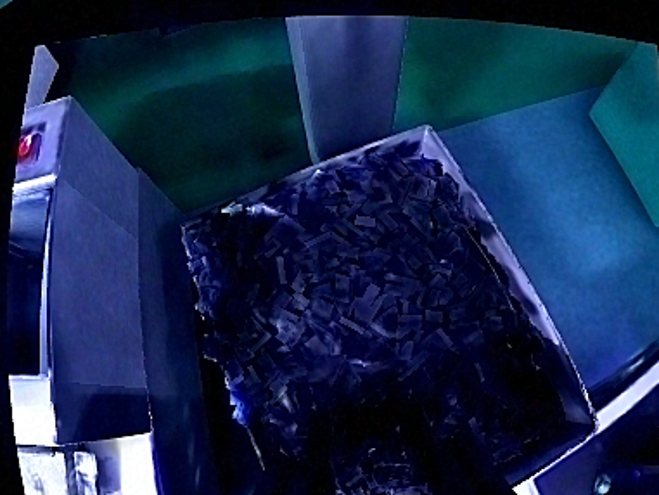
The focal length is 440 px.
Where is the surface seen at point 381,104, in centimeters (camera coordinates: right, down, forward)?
(2.3, -6.4, 19.1)

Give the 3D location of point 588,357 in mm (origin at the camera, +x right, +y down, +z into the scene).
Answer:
(162, 73, 240)

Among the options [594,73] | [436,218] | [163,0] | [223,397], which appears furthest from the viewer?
[594,73]

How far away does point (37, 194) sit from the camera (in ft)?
0.42

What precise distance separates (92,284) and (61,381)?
4.2 centimetres

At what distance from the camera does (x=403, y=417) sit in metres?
0.16

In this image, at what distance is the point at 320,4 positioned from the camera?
1.6cm

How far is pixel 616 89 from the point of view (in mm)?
247

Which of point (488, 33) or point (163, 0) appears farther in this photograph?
point (488, 33)

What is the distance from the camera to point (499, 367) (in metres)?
0.20

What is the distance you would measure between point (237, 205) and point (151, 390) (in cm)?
9.7

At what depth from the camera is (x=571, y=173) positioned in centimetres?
27.8

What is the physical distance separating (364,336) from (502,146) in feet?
0.59

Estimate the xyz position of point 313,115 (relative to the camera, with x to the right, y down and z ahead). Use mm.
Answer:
(-7, -57, 186)

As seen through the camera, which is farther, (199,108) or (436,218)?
(199,108)

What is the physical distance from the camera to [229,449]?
0.24 meters

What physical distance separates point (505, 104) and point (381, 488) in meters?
0.27

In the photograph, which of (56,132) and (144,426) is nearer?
(56,132)

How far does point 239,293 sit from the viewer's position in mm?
197

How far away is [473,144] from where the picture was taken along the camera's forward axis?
0.29 m

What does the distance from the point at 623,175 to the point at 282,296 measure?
26.2cm

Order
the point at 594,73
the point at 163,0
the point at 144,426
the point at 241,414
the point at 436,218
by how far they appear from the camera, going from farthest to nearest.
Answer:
the point at 594,73 > the point at 436,218 > the point at 241,414 > the point at 144,426 > the point at 163,0

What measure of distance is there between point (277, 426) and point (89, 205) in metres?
0.12
